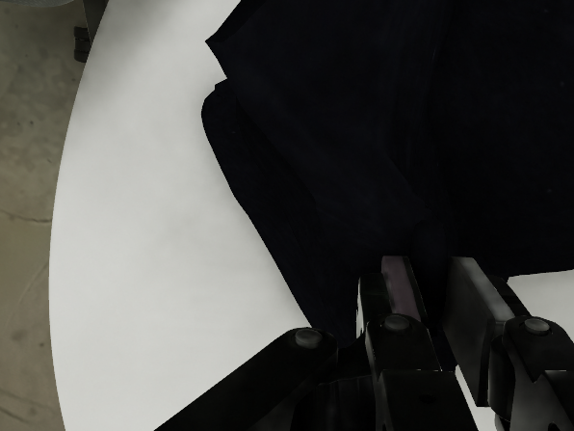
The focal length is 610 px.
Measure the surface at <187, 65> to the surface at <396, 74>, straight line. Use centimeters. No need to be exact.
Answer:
Around 14 centimetres, point to point.
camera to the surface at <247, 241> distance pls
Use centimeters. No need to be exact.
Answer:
It's roughly 33 centimetres from the lens.
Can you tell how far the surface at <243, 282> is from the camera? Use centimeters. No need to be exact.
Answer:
I'd estimate 34 centimetres.
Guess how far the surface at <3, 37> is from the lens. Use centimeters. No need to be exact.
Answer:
Its depth is about 98 centimetres.
